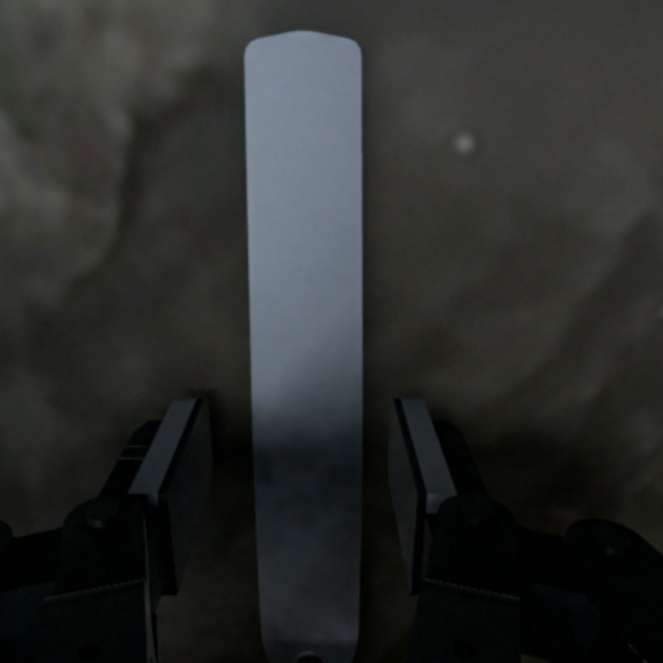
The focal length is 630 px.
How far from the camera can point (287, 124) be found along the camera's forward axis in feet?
0.392

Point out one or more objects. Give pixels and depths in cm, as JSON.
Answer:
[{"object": "grey metal strip", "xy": [301, 463], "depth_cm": 14.9}]

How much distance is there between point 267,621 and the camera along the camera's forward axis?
16.8 cm

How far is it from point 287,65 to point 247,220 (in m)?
0.030

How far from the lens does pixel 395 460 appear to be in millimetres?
134

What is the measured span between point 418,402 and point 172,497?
0.055 metres

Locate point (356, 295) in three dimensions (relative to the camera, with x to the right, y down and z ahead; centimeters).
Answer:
(0.5, -0.8, 13.3)

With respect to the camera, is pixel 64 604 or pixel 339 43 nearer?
pixel 64 604

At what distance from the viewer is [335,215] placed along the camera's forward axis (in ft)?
0.414

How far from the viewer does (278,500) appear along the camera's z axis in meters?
0.153

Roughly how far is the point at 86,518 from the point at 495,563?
2.41 inches

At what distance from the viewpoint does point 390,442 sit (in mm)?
143

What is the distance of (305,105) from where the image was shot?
0.388 feet

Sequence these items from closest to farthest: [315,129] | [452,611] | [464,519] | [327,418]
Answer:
[452,611] → [464,519] → [315,129] → [327,418]

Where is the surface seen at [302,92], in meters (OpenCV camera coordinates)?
(-0.005, -0.045, 0.117)

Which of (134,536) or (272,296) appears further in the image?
(272,296)

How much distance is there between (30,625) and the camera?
0.310 feet

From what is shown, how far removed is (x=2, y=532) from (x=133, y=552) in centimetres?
2.1
